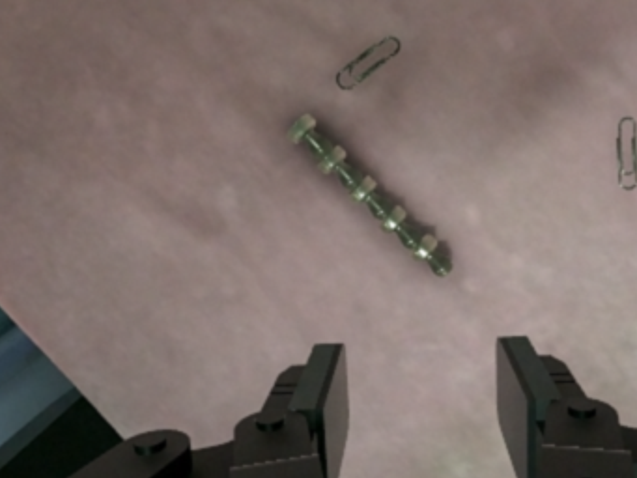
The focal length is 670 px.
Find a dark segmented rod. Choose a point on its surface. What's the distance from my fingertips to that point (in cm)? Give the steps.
Where the fingertips would meet: at (422, 389), depth ≈ 15.4 cm
Dark segmented rod: at (408, 236), depth ≈ 25.6 cm
Forward = object depth - fingertip depth = 25.6 - 15.4 = 10.2 cm
Right of the fingertips ≈ -0.5 cm
Down from the fingertips ≈ -3.4 cm
Straight-line distance = √(forward² + right² + down²) = √(10.2² + (-0.5)² + (-3.4)²) = 10.8 cm
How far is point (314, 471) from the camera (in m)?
0.089
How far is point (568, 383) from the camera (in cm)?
13.7
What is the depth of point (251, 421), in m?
0.115
